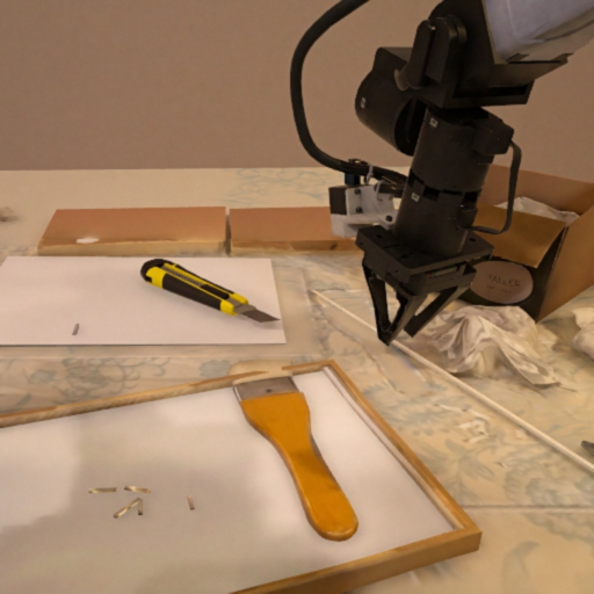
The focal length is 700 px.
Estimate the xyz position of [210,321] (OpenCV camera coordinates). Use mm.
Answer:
(-82, 24, 666)

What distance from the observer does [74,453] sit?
0.473 meters

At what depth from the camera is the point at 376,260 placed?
0.545m

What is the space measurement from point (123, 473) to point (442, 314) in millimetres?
368

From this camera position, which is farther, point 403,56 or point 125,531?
point 403,56

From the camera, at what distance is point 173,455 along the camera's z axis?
18.72 inches

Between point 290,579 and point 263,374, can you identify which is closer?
point 290,579

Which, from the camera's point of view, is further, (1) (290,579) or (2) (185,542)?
(2) (185,542)

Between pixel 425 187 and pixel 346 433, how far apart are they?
190 millimetres

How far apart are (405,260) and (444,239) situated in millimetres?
35

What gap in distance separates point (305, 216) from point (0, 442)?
527 millimetres

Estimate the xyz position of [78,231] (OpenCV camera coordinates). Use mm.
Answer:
(-258, -77, 826)

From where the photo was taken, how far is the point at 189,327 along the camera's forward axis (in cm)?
65.3

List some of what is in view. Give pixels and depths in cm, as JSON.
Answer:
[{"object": "crumpled white tissue", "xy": [469, 343], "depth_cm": 59.1}, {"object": "reddish-brown slab", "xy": [159, 223], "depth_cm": 86.4}, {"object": "flat brush", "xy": [326, 512], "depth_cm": 42.6}, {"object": "wooden framed white board", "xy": [460, 541], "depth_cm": 41.3}]

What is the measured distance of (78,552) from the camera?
39.5 centimetres

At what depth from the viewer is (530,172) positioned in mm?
817

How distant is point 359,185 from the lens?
2.066ft

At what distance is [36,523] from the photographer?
0.413 metres
